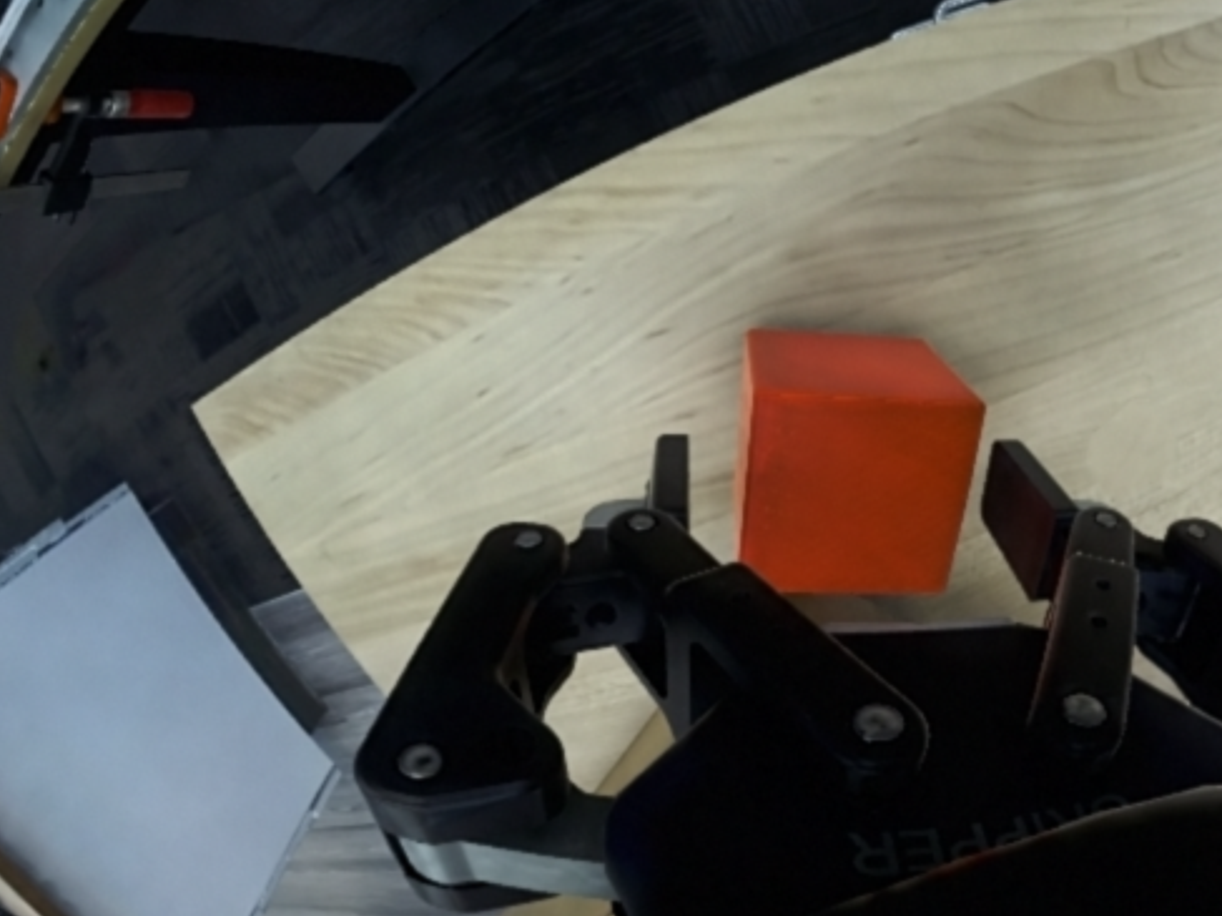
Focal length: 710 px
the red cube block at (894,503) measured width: 5.4 cm
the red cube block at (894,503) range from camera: 15.4 cm
